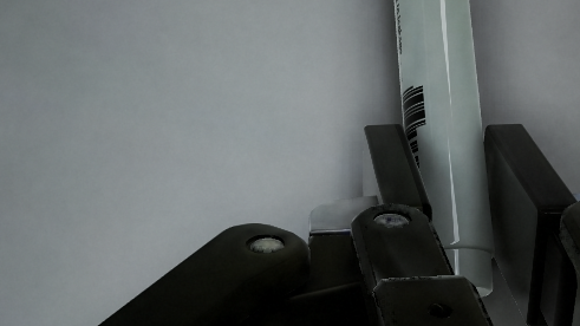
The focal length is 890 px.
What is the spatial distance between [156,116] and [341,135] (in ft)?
0.130

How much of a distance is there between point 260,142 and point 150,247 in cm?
3.2

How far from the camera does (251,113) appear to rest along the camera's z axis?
0.190 metres

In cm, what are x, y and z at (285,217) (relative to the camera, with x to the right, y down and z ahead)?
(-0.1, 1.1, 18.2)

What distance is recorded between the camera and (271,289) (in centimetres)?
11.6

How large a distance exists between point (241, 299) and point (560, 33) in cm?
11.6

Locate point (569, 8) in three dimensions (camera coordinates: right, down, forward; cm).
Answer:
(6.1, -3.4, 19.8)

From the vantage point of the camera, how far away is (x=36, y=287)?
17.8 cm

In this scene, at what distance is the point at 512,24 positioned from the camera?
0.646 ft

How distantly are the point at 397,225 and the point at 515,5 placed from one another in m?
0.091

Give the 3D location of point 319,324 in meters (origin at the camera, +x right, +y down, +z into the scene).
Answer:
(0.004, 0.022, 0.124)

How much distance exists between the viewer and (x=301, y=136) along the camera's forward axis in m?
0.188

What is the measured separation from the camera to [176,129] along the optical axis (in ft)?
0.621

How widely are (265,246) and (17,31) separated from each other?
103 mm

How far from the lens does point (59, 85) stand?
19.3cm

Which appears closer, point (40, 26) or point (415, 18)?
point (415, 18)

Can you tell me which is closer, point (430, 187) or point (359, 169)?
point (430, 187)

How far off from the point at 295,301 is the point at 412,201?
29mm

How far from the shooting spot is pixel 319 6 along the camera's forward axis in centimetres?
19.9

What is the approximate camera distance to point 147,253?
0.590 ft

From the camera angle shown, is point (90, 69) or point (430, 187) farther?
point (90, 69)
